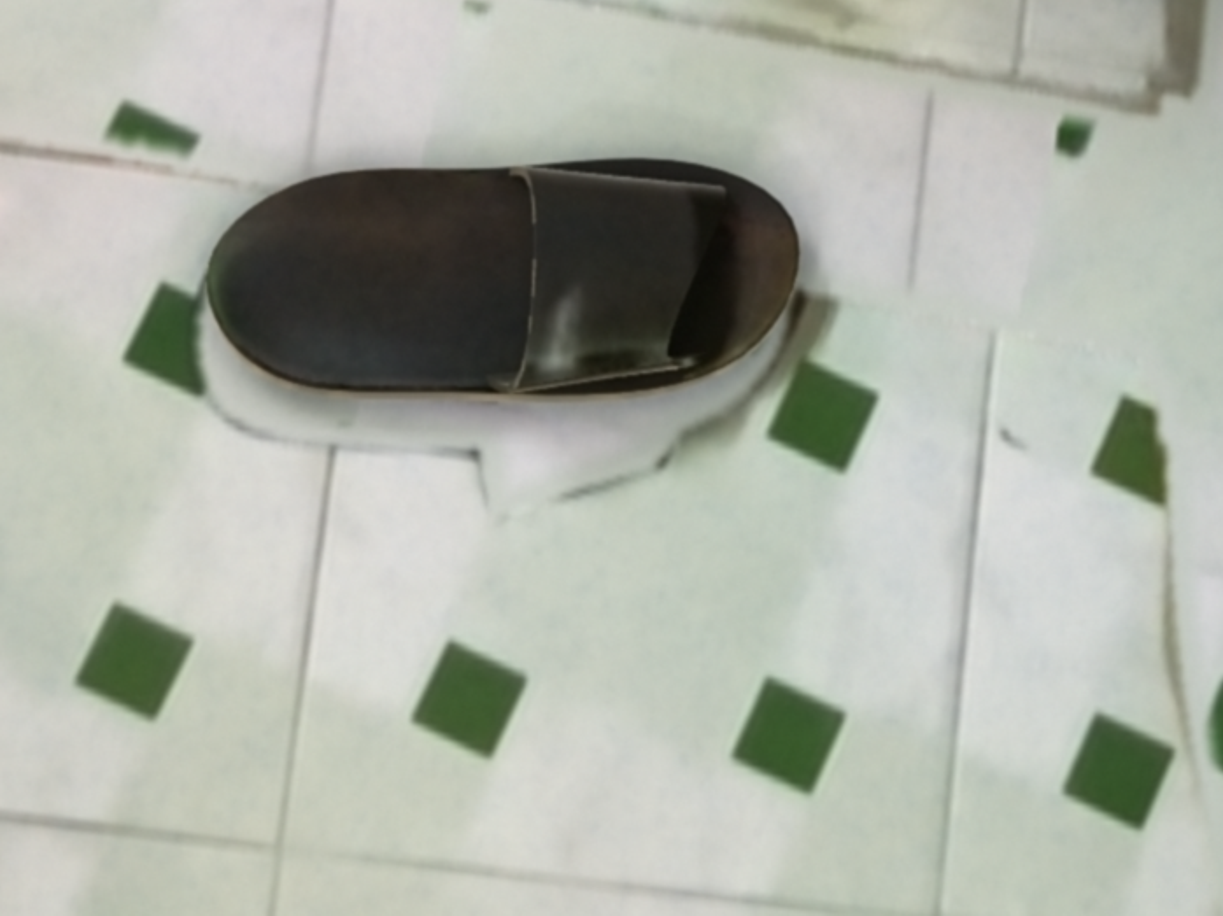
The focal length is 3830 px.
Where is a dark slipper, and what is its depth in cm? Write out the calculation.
Position in the image: (666, 291)
Edge pixels: (207, 297), (798, 271)
Apparent span = √((798 - 207)² + (297 - 271)²) = 592 px
True span ≈ 28.6 cm
Depth = focal length × true span / apparent span = 3830 × 28.6 / 592 = 185.0 cm
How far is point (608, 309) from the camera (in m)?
1.811
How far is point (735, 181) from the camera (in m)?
1.865
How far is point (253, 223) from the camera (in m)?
1.851
